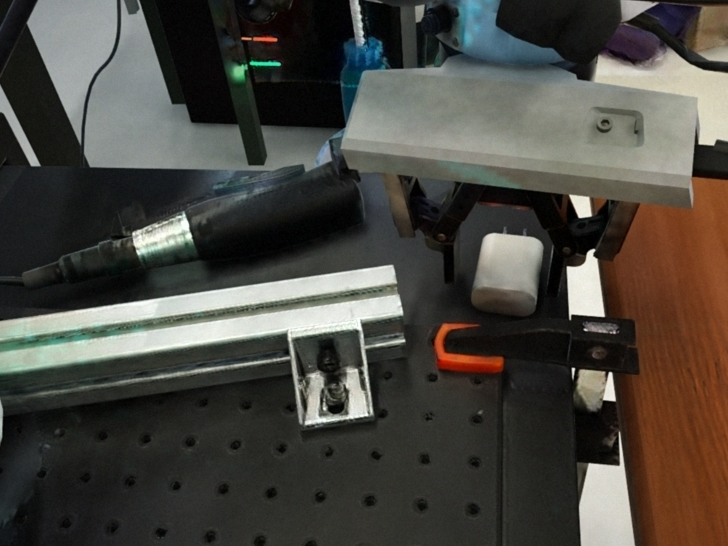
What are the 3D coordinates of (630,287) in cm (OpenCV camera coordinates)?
(15.8, 0.8, 44.3)

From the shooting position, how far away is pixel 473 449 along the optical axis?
38.7 centimetres

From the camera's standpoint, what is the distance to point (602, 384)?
42.2 centimetres

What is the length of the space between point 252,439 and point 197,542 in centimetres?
6.0

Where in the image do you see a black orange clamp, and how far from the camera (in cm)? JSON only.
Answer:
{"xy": [591, 345], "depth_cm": 39.2}

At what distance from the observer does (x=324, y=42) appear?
175.8 cm

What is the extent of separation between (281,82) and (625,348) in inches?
62.83

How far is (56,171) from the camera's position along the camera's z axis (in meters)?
0.61

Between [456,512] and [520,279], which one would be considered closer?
[456,512]

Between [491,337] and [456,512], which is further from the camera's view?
[491,337]

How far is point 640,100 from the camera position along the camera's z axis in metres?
0.28

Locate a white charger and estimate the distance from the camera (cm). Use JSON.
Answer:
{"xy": [507, 254], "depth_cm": 46.4}

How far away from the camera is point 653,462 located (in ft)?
1.20

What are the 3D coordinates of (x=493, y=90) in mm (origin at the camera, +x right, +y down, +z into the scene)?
(51, -72, 295)

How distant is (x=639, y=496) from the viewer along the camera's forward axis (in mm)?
357

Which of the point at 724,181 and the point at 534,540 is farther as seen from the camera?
the point at 724,181

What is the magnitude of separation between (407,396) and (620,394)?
0.11 meters

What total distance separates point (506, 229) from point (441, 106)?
0.681 feet

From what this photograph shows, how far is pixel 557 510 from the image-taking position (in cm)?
37.3
